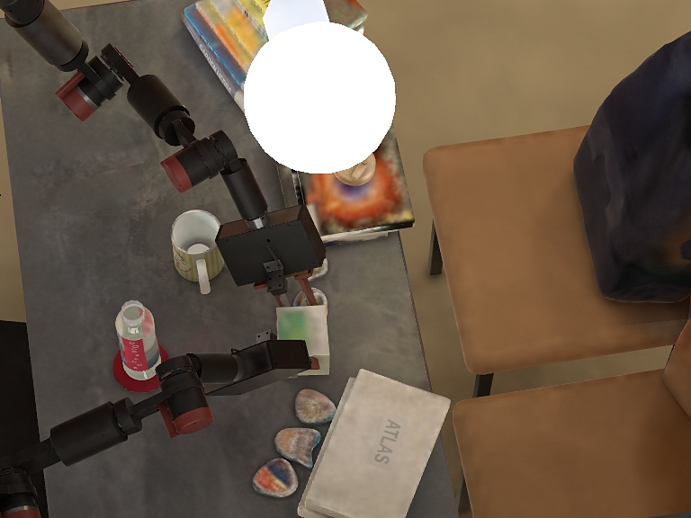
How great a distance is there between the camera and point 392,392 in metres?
3.11

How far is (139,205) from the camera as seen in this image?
3.34m

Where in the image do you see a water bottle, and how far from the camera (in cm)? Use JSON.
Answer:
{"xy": [140, 364], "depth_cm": 313.9}

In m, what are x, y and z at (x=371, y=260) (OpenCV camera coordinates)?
(0.041, 0.002, 3.297)

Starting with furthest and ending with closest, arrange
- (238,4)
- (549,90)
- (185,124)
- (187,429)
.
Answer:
(549,90) > (238,4) > (185,124) > (187,429)

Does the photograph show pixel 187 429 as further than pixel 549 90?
No

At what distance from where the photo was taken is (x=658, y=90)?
339.2 cm

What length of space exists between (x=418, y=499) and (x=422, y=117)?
134.6 centimetres

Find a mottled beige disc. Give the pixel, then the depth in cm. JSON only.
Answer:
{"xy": [320, 409], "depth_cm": 317.2}

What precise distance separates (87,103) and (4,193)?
1073 millimetres

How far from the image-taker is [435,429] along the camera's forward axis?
3.08 meters

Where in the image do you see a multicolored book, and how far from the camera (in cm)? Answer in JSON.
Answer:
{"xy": [236, 69], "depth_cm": 340.8}

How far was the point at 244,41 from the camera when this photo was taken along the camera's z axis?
339.5 cm

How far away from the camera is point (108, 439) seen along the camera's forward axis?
2862 mm

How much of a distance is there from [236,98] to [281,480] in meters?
0.67

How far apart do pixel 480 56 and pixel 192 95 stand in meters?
1.08

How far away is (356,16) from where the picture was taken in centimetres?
337.8

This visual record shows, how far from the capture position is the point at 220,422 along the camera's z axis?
3.17 meters

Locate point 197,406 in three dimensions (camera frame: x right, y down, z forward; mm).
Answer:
(-201, 201, 2840)

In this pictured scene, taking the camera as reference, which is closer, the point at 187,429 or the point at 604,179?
the point at 187,429
